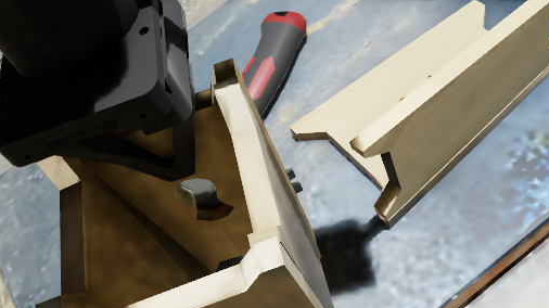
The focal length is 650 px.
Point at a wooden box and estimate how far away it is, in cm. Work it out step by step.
Location: (115, 273)
Opposite edges: (60, 277), (301, 205)
Span in the image = √((301 - 60)² + (277 - 205)²) = 252 px
Real span ≈ 12.2 cm
Distance from the camera = focal length · real span / span in the image = 650 · 12.2 / 252 = 31.5 cm
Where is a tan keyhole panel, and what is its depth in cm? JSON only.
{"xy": [397, 140], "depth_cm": 34.5}
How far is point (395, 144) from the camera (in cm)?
34.6
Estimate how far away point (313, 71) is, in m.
0.49
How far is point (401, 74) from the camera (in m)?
0.45
